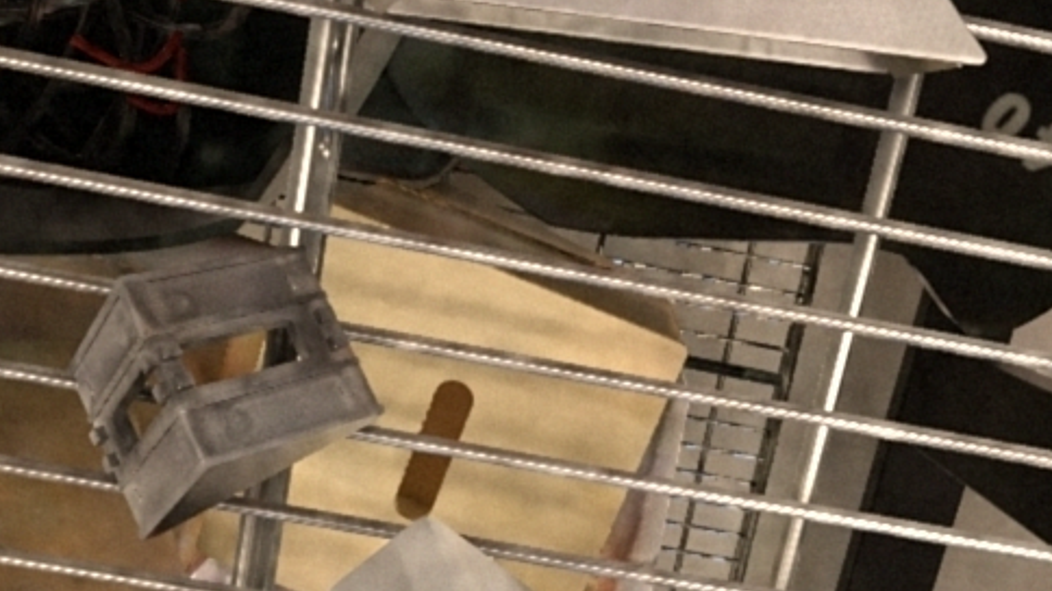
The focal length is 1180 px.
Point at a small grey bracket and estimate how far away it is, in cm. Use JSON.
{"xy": [194, 453], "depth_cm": 20.7}
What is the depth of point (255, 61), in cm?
43.7
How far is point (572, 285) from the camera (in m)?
0.474
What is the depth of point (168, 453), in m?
0.215
